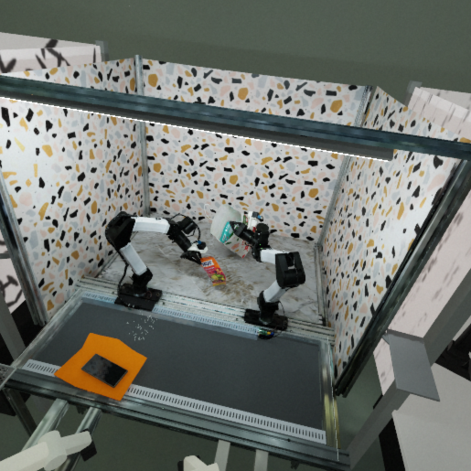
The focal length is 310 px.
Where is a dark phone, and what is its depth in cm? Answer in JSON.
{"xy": [101, 369], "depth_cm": 114.9}
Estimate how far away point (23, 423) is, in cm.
128.7
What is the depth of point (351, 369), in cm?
107.9
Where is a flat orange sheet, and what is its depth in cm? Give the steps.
Pixel: (107, 349)
Edge pixels: (85, 390), (117, 339)
Apparent span = √((117 − 85)² + (390 − 339)²) = 60 px
Actual span ≈ 21.8 cm
Depth = focal length × actual span ÷ apparent span = 310 × 21.8 ÷ 60 = 112.6 cm
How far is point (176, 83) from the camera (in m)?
1.701
